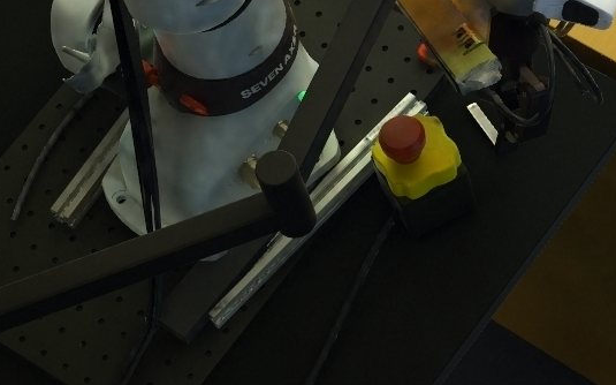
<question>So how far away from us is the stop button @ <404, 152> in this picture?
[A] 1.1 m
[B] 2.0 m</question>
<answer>[B]</answer>
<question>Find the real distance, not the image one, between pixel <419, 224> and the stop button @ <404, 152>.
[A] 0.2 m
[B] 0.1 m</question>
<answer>[B]</answer>
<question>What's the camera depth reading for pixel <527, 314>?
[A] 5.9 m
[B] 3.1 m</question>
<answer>[B]</answer>
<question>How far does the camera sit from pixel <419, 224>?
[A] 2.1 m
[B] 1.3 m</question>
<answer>[A]</answer>
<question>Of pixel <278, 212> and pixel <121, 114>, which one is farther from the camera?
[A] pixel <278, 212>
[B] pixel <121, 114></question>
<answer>[B]</answer>
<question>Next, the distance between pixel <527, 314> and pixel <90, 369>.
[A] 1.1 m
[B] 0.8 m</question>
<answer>[A]</answer>
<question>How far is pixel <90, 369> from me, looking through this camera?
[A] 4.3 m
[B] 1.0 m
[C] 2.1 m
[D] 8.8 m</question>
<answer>[C]</answer>
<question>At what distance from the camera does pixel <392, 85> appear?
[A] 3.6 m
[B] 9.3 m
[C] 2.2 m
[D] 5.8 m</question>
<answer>[C]</answer>
